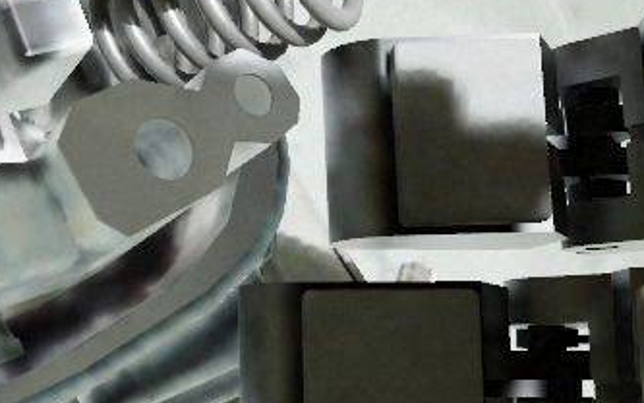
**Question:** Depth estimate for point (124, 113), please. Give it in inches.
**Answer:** 4.4

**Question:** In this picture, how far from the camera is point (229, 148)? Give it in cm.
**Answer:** 12.0

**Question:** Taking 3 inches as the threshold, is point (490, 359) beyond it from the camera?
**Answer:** Yes.

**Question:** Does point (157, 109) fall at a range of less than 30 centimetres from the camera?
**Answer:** Yes.

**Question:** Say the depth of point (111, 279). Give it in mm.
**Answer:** 154

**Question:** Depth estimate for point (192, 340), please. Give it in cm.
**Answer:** 14.8

